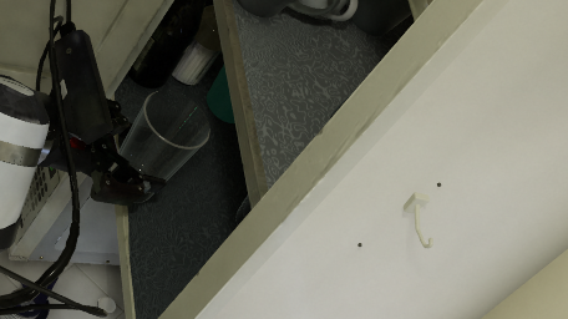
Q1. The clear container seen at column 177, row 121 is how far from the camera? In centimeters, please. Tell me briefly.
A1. 140 centimeters.

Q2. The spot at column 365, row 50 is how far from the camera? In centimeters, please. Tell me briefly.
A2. 140 centimeters.

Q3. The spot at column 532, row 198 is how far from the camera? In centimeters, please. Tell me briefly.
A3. 110 centimeters.

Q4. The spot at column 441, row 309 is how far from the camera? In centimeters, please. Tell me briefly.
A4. 126 centimeters.

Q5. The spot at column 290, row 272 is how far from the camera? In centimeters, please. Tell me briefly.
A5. 114 centimeters.

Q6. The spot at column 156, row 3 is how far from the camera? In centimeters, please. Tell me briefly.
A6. 140 centimeters.

